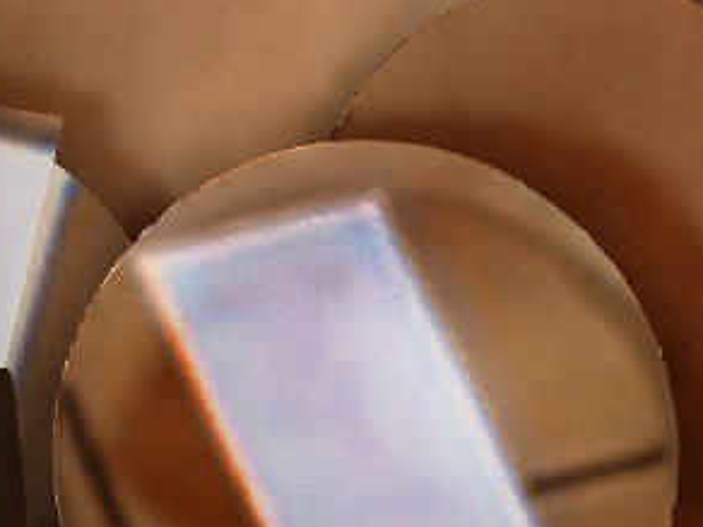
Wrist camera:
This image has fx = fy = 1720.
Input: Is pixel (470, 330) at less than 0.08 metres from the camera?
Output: no
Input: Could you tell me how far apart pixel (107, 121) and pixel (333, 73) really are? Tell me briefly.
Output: Best guess: 0.021 metres.
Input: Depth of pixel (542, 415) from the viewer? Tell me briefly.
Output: 0.137 metres.
